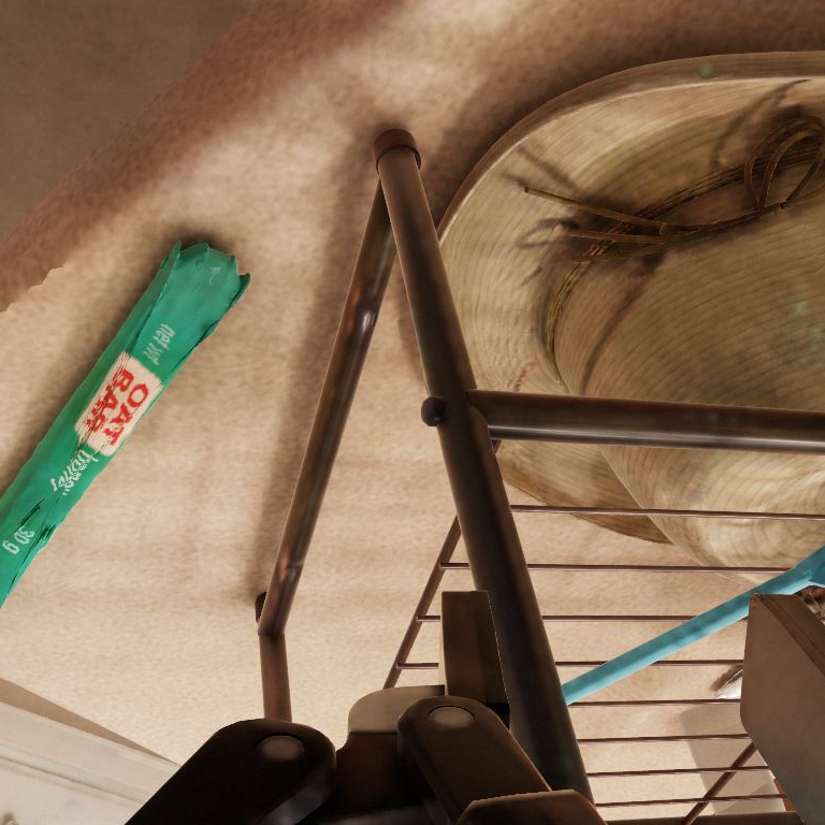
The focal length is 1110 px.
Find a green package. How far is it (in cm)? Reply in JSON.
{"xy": [54, 491], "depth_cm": 49.2}
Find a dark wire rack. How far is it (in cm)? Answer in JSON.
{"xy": [463, 442], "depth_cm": 30.1}
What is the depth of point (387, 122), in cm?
40.9
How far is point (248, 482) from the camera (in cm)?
53.8
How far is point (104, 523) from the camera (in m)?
0.544
